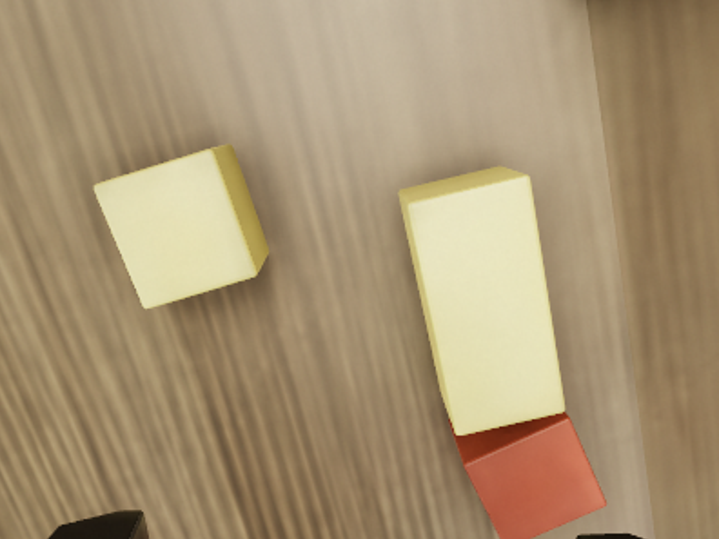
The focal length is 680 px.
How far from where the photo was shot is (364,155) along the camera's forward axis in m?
0.177

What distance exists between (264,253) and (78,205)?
50 millimetres

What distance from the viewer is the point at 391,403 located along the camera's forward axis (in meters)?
0.193

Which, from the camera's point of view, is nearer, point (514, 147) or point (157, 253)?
point (157, 253)

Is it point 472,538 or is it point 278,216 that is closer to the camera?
point 278,216

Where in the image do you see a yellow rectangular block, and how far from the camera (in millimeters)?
(472, 235), 154 millimeters

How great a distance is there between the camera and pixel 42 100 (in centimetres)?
17.3

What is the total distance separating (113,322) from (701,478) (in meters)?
0.180

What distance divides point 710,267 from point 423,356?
3.27 inches

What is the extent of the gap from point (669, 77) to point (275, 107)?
100 millimetres

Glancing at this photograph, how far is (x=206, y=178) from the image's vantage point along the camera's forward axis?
0.150 metres

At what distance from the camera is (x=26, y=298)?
0.184 m

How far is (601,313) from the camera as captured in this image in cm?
18.8

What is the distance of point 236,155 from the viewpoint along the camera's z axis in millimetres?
177

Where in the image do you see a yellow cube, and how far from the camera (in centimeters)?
(178, 202), 15.1 centimeters

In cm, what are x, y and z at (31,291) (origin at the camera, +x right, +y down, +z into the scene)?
(-8.8, 0.6, 18.3)

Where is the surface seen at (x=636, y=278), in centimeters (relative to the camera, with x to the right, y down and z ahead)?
(7.7, 0.3, 18.6)

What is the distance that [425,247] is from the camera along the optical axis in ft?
0.506

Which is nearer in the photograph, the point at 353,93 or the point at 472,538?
the point at 353,93
